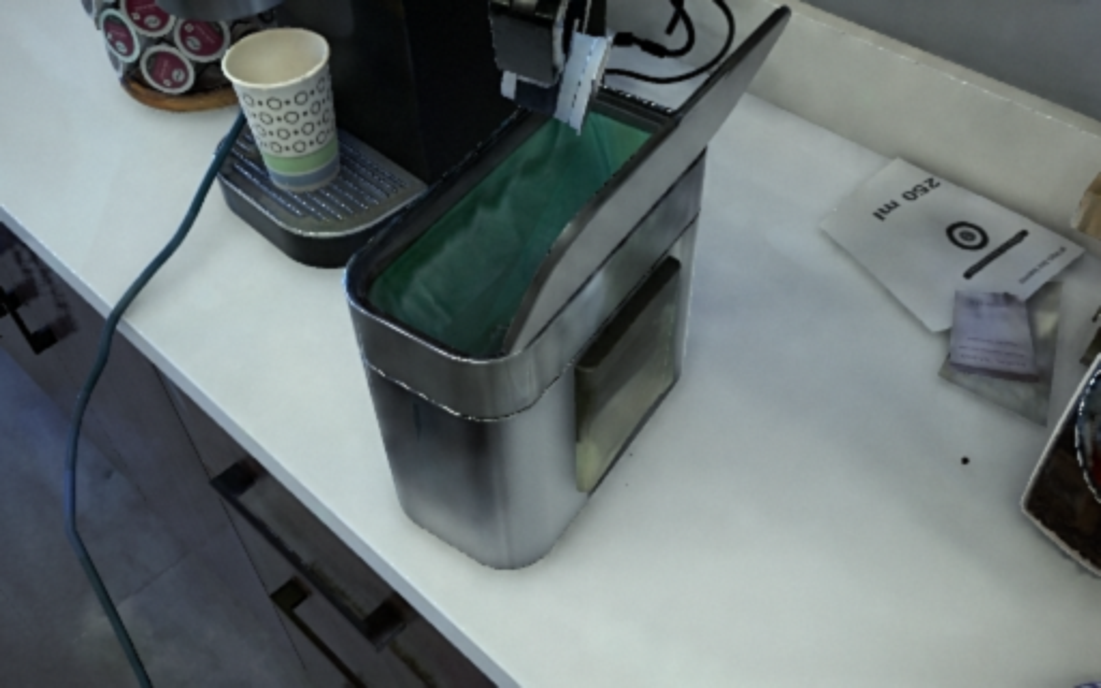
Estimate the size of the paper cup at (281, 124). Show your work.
Actual size ≈ 13.2 cm
Edge pixels: (272, 28), (288, 188)
Size in the image = √((288 - 272)² + (188 - 28)²) = 161 px
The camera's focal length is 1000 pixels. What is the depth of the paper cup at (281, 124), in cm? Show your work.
Distance from the camera = focal length · actual size / size in the image = 1000 · 13.2 / 161 = 82.0 cm
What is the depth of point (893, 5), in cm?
86.4
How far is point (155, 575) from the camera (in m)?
1.625
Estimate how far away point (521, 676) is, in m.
0.611
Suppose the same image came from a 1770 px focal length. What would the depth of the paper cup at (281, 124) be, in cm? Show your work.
Distance from the camera = focal length · actual size / size in the image = 1770 · 13.2 / 161 = 145.1 cm
